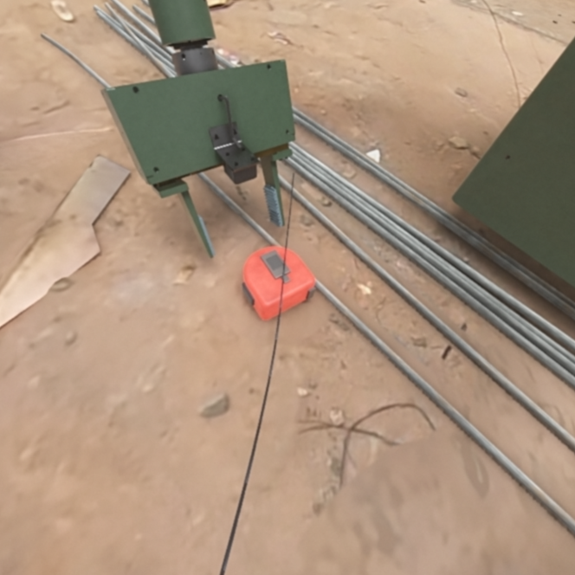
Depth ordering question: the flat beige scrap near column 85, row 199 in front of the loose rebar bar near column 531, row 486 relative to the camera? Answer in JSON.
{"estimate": false}

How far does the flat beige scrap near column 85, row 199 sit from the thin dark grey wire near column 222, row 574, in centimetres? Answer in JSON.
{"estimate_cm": 40.3}

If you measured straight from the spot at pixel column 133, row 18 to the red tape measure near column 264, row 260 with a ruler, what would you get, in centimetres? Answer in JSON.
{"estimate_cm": 69.4}

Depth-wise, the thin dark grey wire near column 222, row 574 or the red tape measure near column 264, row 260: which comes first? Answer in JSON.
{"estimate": "thin dark grey wire"}

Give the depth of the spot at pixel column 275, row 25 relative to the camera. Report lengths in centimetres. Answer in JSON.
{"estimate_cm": 70.5}

